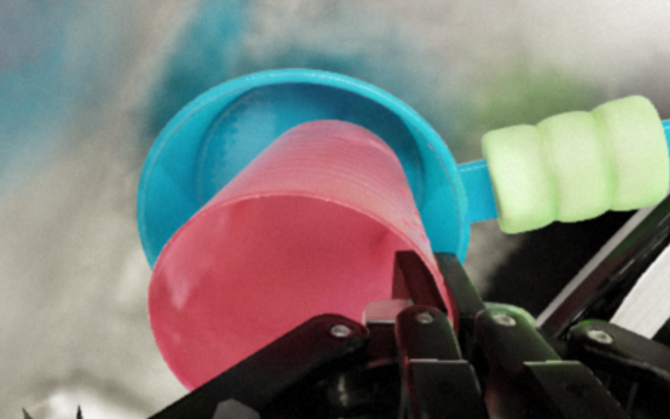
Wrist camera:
Q: Distance of point x=659, y=14 from the lens?
[A] 0.93 m
[B] 0.21 m
[C] 0.44 m
A: [B]
Q: Distance of point x=99, y=34 from the lens?
[A] 0.16 m
[B] 0.04 m
[C] 0.08 m
A: [A]
Q: Distance of point x=620, y=71 from the lens?
[A] 0.13 m
[B] 0.22 m
A: [B]
Q: Distance of point x=67, y=143 from the lens?
[A] 0.30 m
[B] 0.18 m
[C] 0.11 m
[D] 0.06 m
A: [B]
Q: Distance of point x=371, y=24 from the lens?
[A] 0.13 m
[B] 0.22 m
A: [B]
Q: Distance of point x=503, y=140 from the lens?
[A] 0.06 m
[B] 0.11 m
[C] 0.19 m
A: [C]
Q: Depth of point x=138, y=299 from the viewer?
[A] 1.23 m
[B] 0.28 m
[C] 0.14 m
[D] 0.59 m
A: [B]
Q: how far is point x=67, y=143 from point x=620, y=71 in real life
[A] 0.04 m
[B] 0.11 m
[C] 0.20 m
[D] 0.06 m
A: [C]
